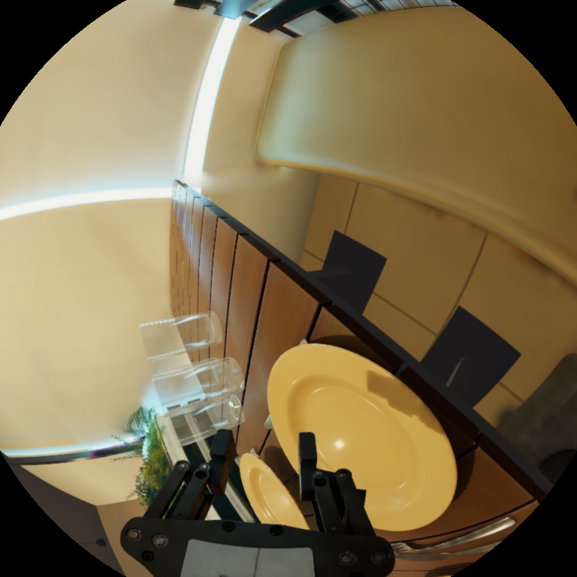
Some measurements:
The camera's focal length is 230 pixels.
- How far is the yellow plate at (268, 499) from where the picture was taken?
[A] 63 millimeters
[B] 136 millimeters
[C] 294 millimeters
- [C] 294 millimeters
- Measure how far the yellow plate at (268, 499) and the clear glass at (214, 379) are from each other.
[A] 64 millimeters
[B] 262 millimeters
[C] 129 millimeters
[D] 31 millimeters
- [B] 262 millimeters
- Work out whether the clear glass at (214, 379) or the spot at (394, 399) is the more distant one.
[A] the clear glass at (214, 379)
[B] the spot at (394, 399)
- [A] the clear glass at (214, 379)
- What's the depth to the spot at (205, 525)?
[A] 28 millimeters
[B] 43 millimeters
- [B] 43 millimeters
